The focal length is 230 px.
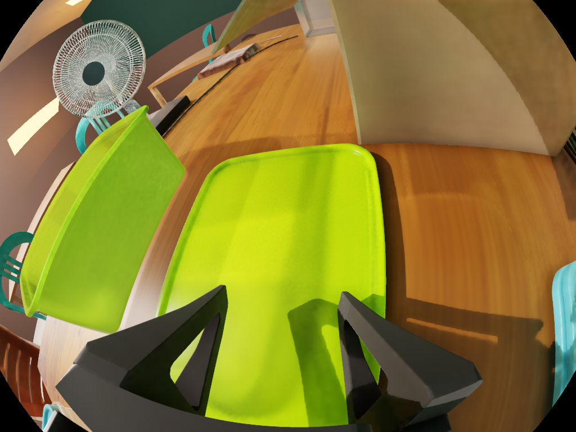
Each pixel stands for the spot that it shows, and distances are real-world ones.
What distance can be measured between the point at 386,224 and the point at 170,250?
0.19 metres

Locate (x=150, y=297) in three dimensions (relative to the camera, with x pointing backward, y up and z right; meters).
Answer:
(-0.168, -0.074, -0.124)

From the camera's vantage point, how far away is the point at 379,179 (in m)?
0.16

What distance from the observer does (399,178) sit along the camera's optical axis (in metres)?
0.16

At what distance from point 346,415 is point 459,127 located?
0.22 meters

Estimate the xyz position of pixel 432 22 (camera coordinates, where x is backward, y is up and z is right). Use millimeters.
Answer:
(-83, 122, 91)

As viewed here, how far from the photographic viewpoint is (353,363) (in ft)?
0.27

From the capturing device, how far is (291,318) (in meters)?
0.12

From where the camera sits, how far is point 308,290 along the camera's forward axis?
12.6 centimetres

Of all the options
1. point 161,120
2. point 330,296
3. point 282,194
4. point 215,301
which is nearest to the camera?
point 215,301

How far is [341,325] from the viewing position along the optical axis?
9.8 cm

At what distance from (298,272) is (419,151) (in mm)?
144

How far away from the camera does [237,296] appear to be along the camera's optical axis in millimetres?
137

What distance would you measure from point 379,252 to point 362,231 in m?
0.02

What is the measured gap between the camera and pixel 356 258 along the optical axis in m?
0.13

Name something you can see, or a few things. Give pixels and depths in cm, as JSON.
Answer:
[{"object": "electric fan", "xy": [95, 70], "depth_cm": 49.3}, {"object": "black rectangular block", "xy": [172, 108], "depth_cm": 37.9}, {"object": "pink cloth", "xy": [226, 58], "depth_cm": 50.6}, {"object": "teal plastic chair", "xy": [84, 124], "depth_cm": 88.0}, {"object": "green plastic container", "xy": [74, 281], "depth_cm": 11.7}]

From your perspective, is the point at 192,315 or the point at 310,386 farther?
the point at 310,386

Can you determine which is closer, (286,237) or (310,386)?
(310,386)
